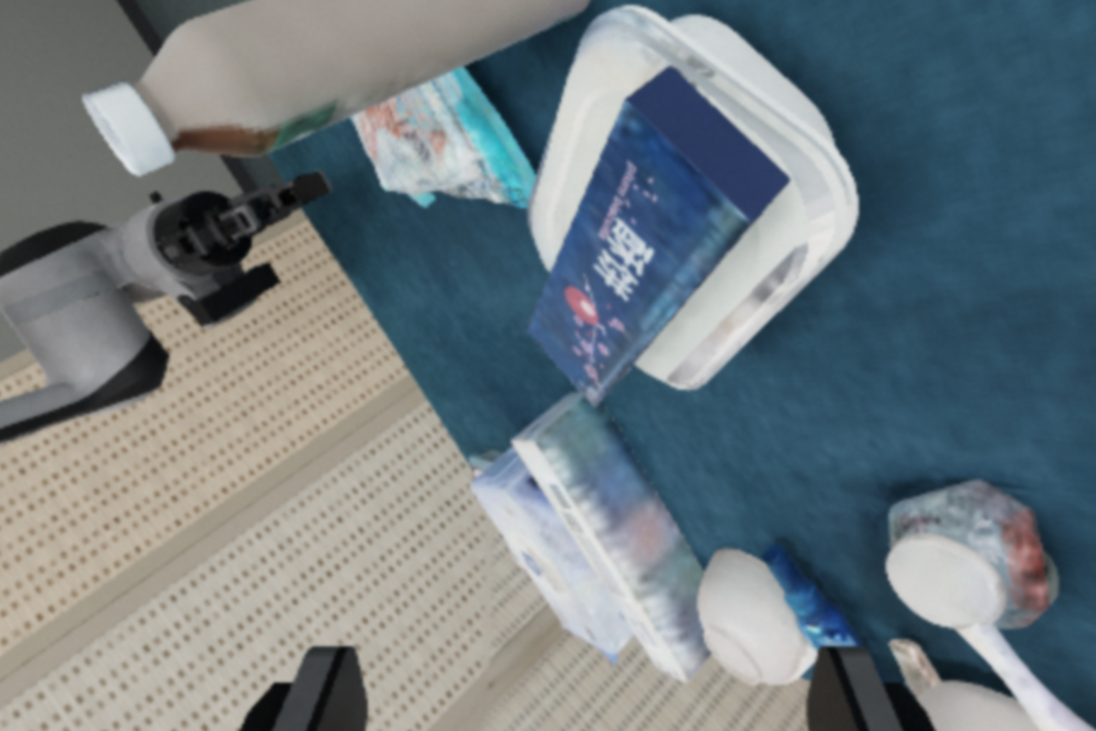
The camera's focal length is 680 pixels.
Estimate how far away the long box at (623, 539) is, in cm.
60.8
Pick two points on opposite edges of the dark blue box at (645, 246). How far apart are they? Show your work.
Real size ≈ 6.0 cm
Endpoints: (583, 193), (696, 290)
Apparent size = √((696 − 583)² + (290 − 193)²) = 149 px
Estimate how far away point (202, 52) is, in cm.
24.3
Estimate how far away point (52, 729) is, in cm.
95.8
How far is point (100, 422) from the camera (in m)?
1.142
